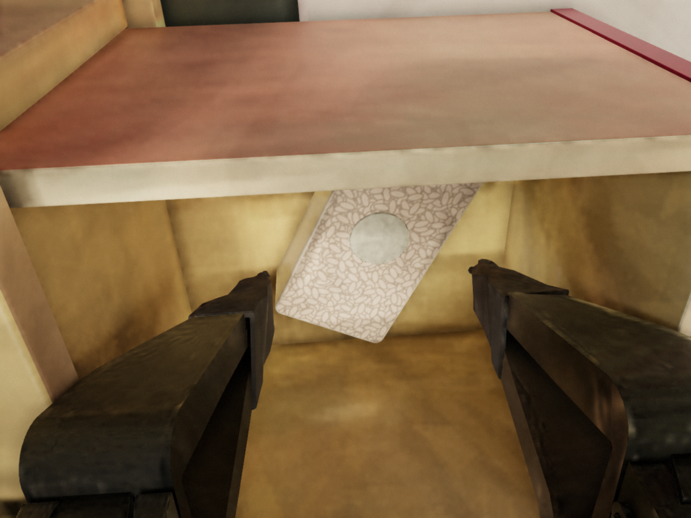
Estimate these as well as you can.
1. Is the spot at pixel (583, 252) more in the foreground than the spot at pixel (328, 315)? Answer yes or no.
Yes
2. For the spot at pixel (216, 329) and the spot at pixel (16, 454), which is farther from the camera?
The spot at pixel (216, 329)
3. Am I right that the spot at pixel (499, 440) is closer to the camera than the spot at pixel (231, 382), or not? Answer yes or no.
No
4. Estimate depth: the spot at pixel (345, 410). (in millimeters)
Approx. 181 millimetres
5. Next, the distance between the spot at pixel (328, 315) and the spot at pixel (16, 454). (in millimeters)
Approx. 99 millimetres
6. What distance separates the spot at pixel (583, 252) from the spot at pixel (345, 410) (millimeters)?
Approx. 87 millimetres
